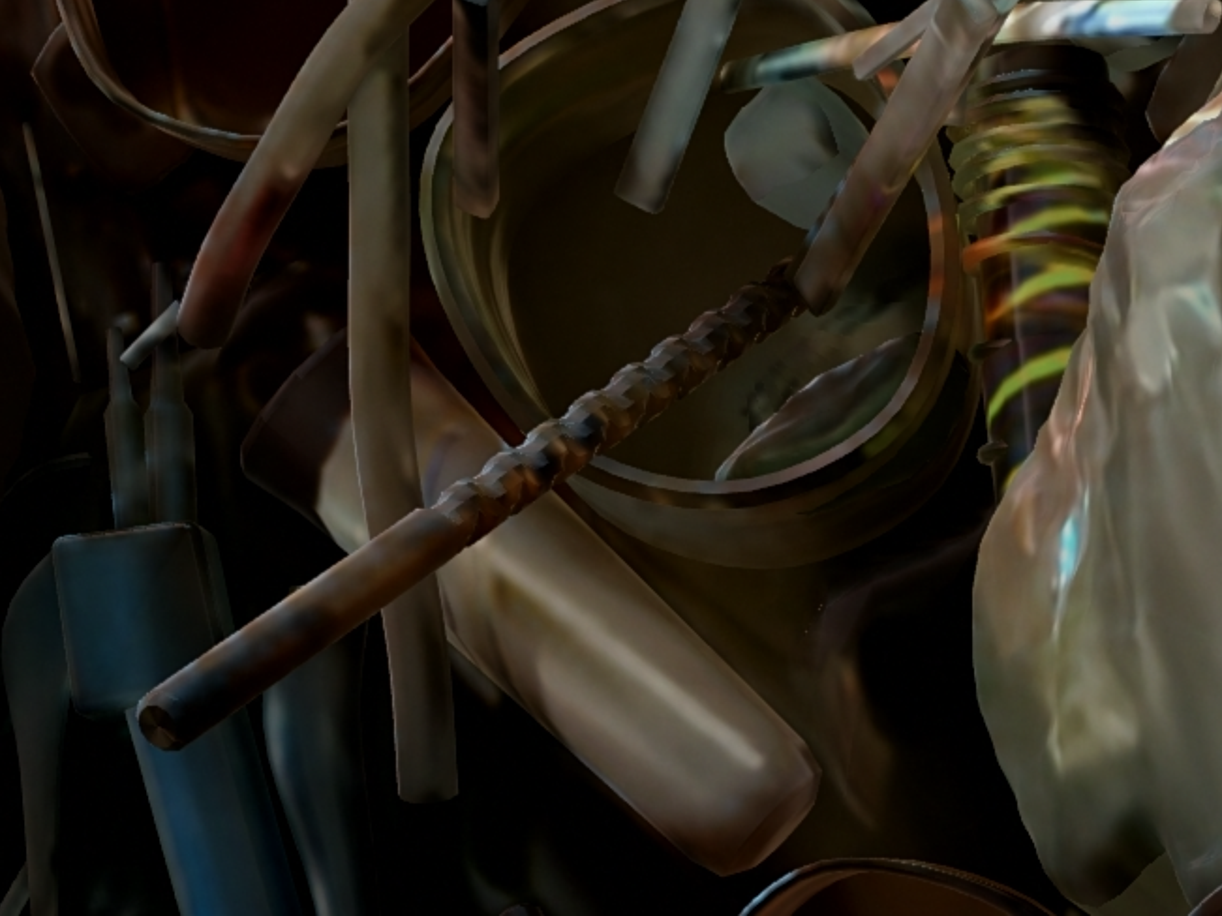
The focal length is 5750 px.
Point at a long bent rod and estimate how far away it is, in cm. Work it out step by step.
Position in the image: (383, 460)
Endpoints: (349, 284), (409, 282)
Size in the image = sqrt((409 - 349)^2 + (284 - 282)^2) = 60 px
True size: about 1.6 cm
Distance from the camera = focal length * true size / size in the image = 5750 * 1.6 / 60 = 153.3 cm
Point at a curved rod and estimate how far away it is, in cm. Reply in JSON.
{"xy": [224, 246], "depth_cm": 160.4}
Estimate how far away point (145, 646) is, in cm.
164.0
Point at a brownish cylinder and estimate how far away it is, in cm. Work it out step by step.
Position in the image: (571, 637)
Endpoints: (567, 748), (688, 627)
Size in the image = sqrt((688 - 567)^2 + (748 - 627)^2) = 171 px
True size: about 4.8 cm
Distance from the camera = focal length * true size / size in the image = 5750 * 4.8 / 171 = 161.4 cm
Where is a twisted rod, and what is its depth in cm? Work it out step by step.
Position in the image: (263, 642)
Endpoints: (458, 482), (491, 531)
Size in the image = sqrt((491 - 458)^2 + (531 - 482)^2) = 59 px
True size: about 1.5 cm
Distance from the camera = focal length * true size / size in the image = 5750 * 1.5 / 59 = 146.2 cm
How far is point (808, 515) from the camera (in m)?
1.54
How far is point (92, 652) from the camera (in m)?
1.64
